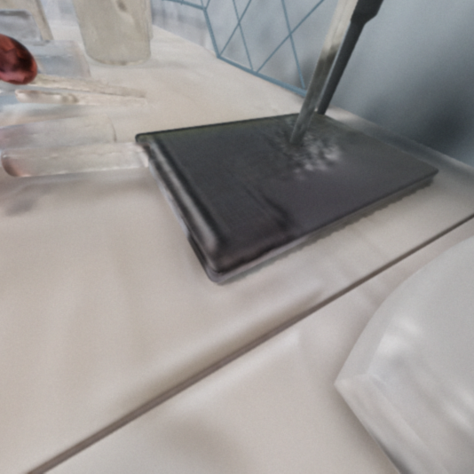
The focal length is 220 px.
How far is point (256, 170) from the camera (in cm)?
10.1
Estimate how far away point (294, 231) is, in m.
0.075
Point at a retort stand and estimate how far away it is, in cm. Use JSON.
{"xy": [264, 209], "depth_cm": 8.2}
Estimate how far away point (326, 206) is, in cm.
8.6
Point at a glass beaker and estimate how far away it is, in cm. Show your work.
Location: (102, 27)
Endpoints: (76, 16), (146, 9)
Span in the image = √((146 - 76)² + (16 - 9)²) = 70 px
True span ≈ 7.1 cm
Distance = focal length × true span / span in the image = 220 × 7.1 / 70 = 22.3 cm
